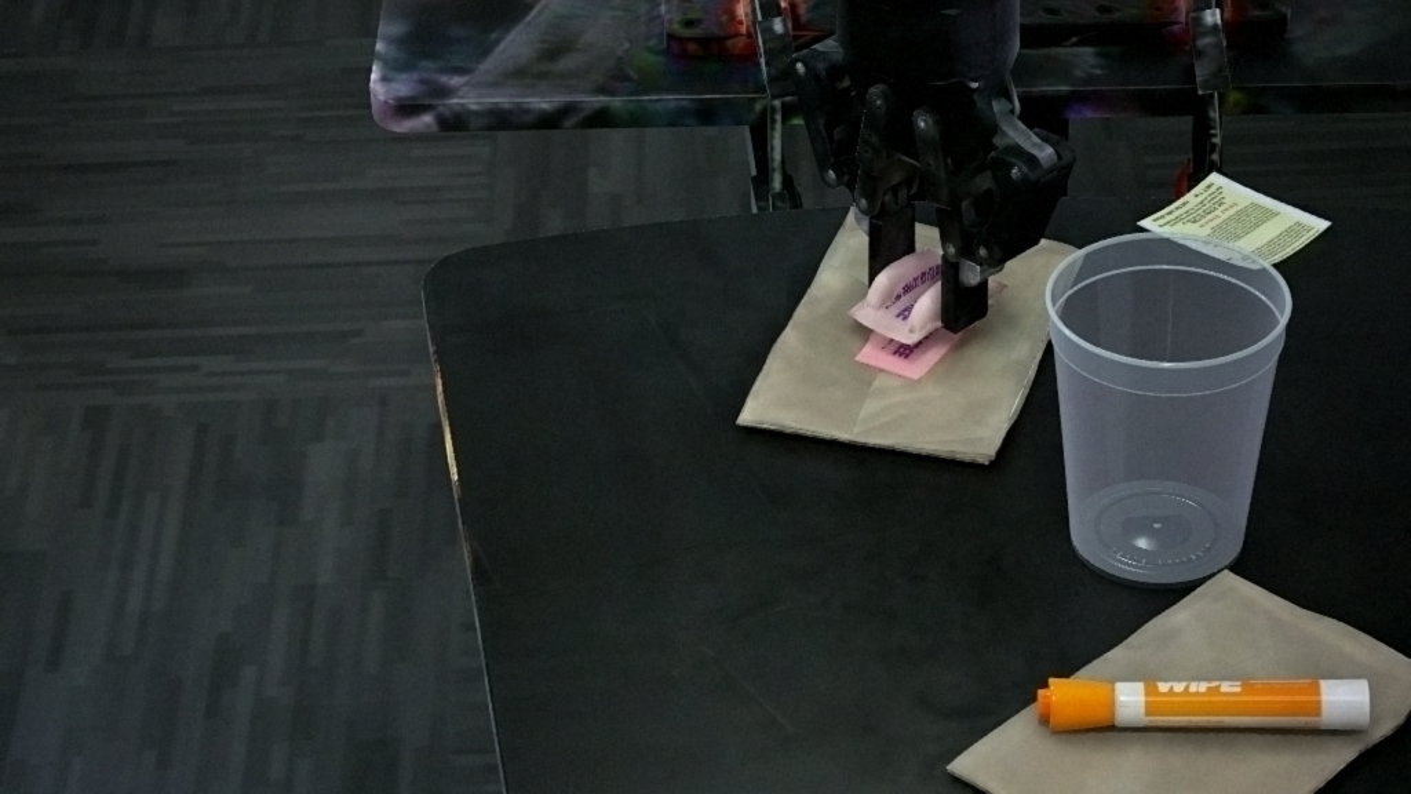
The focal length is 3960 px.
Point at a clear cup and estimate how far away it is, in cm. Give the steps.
Position in the image: (1181, 502)
Endpoints: (1161, 231), (1198, 584)
Size in pixels = √((1198 − 1161)² + (584 − 231)²) = 355 px
Physical size ≈ 13.6 cm
Distance from the camera = focal length × physical size ÷ size in pixels = 3960 × 13.6 ÷ 355 = 151.7 cm
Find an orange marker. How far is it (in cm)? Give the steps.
Position in the image: (1181, 699)
Endpoints: (1115, 705), (1369, 705)
Size in pixels = 1369 − 1115 = 254 px
Physical size ≈ 9.2 cm
Distance from the camera = focal length × physical size ÷ size in pixels = 3960 × 9.2 ÷ 254 = 143.4 cm
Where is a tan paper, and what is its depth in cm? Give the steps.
Position in the image: (823, 392)
Endpoints: (778, 340), (874, 379)
Size in pixels = √((874 − 778)² + (379 − 340)²) = 104 px
Physical size ≈ 4.4 cm
Distance from the camera = focal length × physical size ÷ size in pixels = 3960 × 4.4 ÷ 104 = 167.5 cm
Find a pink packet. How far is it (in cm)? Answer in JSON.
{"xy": [904, 310], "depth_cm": 165.2}
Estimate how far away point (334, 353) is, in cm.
346.9
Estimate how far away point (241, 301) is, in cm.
354.1
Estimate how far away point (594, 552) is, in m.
1.553
